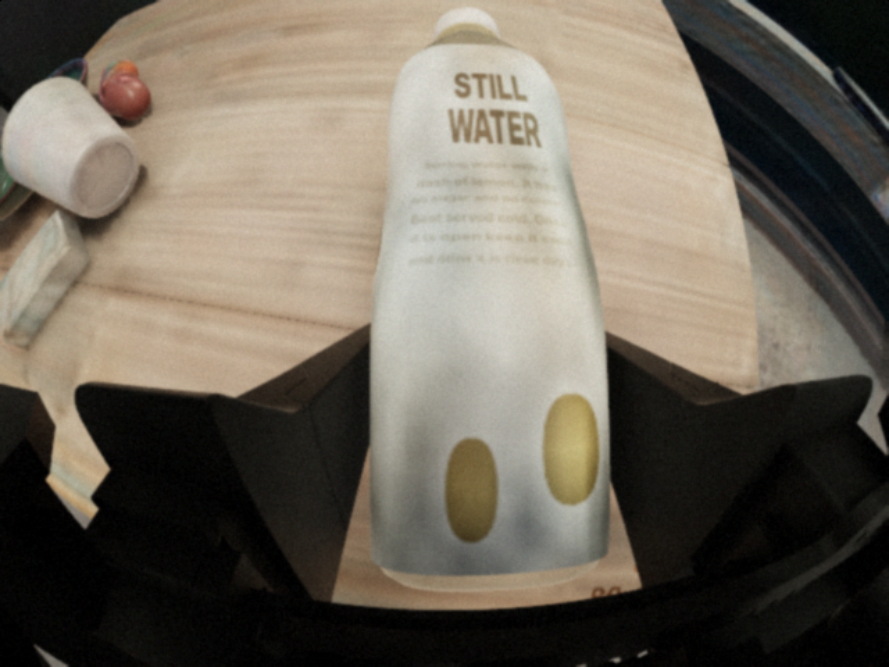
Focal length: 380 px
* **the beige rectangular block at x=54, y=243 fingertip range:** 0.289 m
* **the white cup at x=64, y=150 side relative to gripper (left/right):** left
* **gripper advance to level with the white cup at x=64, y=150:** 0.072 m
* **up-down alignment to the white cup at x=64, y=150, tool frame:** 0.091 m up
